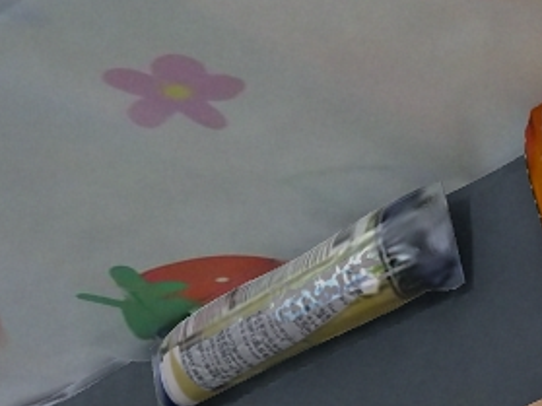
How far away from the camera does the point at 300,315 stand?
2.353 feet

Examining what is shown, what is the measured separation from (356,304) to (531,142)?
141 millimetres

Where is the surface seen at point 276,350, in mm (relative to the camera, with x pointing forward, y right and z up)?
(743, 4, -91)

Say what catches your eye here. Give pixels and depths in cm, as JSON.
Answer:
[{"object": "wrapped biscuit roll", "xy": [307, 302], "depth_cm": 71.0}]

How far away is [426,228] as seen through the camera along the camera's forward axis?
66.4cm

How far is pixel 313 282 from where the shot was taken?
707mm

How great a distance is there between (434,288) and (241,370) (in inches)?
6.46

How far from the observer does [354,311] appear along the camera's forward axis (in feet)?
2.275

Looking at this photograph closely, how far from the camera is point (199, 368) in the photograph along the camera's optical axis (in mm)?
787

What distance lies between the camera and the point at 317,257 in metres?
0.712

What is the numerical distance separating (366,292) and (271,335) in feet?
0.275

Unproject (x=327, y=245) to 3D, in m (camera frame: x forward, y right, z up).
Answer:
(0.710, 0.034, -0.025)

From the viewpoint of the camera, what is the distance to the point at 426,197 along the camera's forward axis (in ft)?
2.208

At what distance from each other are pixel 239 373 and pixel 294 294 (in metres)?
0.083

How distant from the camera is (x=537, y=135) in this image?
2.054 ft
